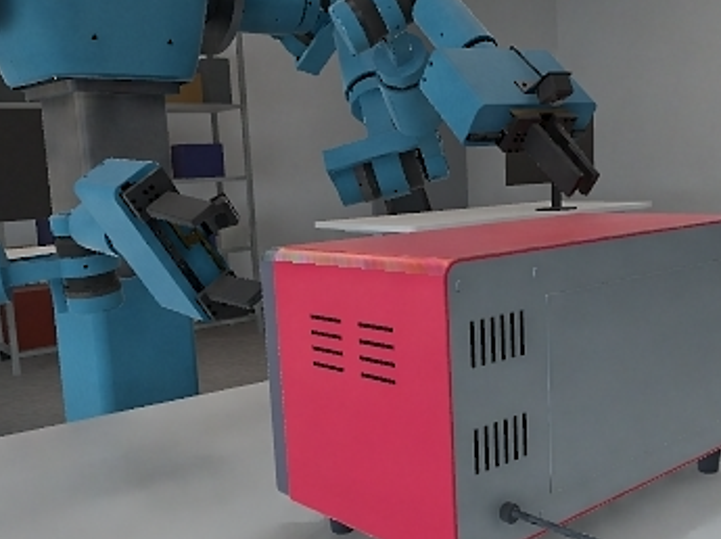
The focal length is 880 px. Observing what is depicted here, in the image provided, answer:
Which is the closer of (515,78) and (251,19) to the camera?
(515,78)

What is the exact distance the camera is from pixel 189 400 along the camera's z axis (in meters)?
1.001

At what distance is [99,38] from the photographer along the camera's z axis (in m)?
1.088

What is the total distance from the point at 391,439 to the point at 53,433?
52.1 centimetres

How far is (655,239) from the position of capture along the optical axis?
22.48 inches

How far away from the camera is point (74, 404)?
1216 millimetres

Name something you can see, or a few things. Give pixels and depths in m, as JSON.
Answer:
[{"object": "toaster oven", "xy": [408, 416], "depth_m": 0.487}]

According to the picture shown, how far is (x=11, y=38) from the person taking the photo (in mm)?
1093

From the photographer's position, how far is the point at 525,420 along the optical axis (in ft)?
1.638

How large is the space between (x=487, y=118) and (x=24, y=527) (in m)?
0.489

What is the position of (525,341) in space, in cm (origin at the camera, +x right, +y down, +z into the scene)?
(9.5, 4.1, 49.6)

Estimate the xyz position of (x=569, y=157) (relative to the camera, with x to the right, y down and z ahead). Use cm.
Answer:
(18.3, -9.8, 76.0)

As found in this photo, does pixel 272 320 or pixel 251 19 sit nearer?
pixel 272 320

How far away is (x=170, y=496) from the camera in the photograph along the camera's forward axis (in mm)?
702

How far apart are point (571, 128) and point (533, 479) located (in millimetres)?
392

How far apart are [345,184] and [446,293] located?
2.361 ft

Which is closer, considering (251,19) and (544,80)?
(544,80)

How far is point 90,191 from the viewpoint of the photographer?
737 millimetres
